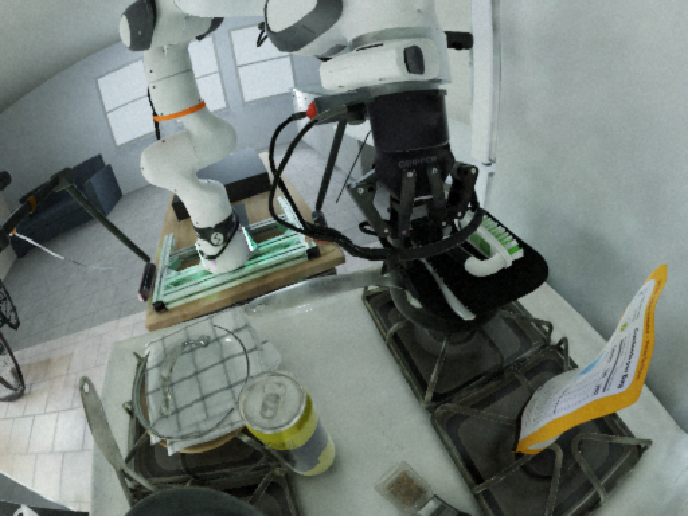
### am i right that the white upright panel at (484, 126) is further from camera than the glass lid at (208, 395)
Yes

### am i right that the silver spoon at (450, 298) is further from camera than the food pouch at (626, 364)
Yes

### am i right that the surface at (204, 202) is further from camera than the surface at (528, 18)
Yes

### am i right that the surface at (121, 393) is further from camera than the surface at (167, 481)
Yes

